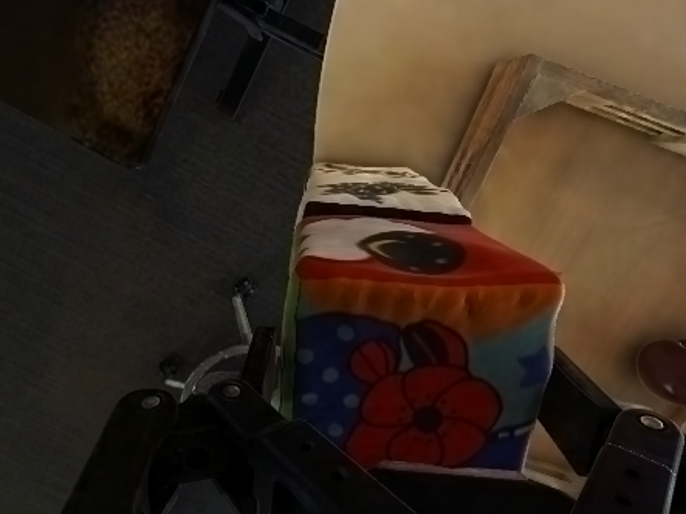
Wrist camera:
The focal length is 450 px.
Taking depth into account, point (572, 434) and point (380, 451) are 0.054 meters apart.
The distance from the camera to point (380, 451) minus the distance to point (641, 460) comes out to 0.047 meters.
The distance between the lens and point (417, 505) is 0.084 meters.
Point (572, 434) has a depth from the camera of 0.133 meters.
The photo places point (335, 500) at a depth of 0.074 meters.
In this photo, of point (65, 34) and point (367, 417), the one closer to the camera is point (367, 417).
